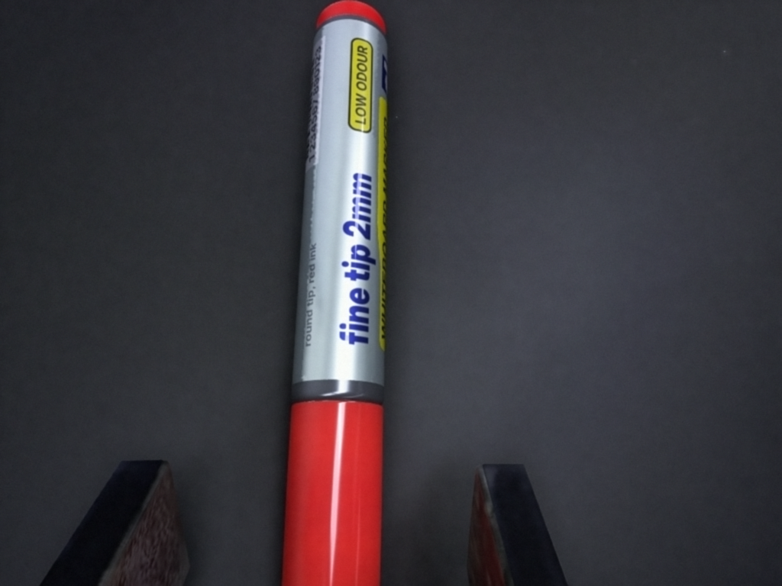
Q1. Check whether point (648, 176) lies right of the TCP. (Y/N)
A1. Y

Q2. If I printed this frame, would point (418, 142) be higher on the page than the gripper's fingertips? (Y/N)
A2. Y

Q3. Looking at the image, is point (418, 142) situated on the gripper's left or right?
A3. right

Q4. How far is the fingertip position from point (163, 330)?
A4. 5.9 cm

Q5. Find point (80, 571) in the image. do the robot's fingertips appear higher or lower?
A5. higher

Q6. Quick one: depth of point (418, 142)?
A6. 13.7 cm

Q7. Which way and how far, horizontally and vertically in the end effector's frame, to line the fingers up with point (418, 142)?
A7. 1.6 cm to the right and 4.4 cm up

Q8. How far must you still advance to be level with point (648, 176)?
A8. 6.8 cm

